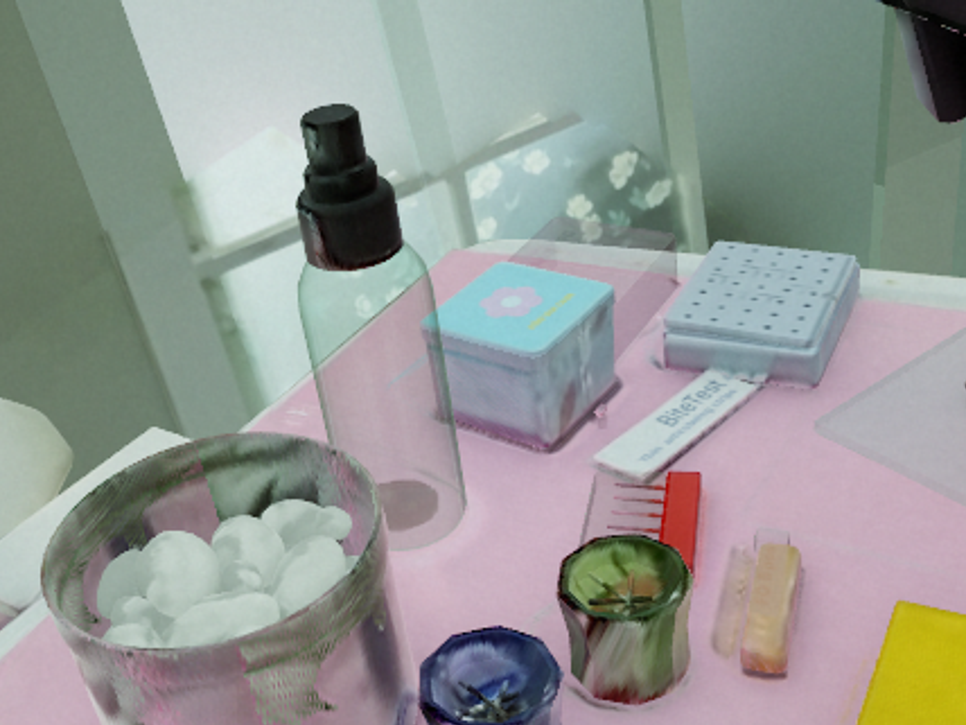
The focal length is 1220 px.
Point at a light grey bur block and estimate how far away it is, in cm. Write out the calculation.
Location: (811, 294)
Edge pixels: (675, 300), (846, 324)
Span in pixels = √((846 - 675)² + (324 - 300)²) = 173 px
Physical span ≈ 5.6 cm
Depth = focal length × physical span / span in pixels = 1220 × 5.6 / 173 = 39.5 cm
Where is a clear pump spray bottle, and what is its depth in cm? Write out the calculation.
Location: (416, 459)
Edge pixels: (322, 414), (448, 386)
Span in pixels = √((448 - 322)² + (414 - 386)²) = 129 px
Physical span ≈ 3.5 cm
Depth = focal length × physical span / span in pixels = 1220 × 3.5 / 129 = 33.1 cm
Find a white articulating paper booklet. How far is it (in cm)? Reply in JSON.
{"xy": [664, 434], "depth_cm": 37.1}
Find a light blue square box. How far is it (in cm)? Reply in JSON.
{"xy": [515, 326], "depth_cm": 37.1}
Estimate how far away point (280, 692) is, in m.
0.247
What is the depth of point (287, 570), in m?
0.277
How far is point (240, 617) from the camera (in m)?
0.264
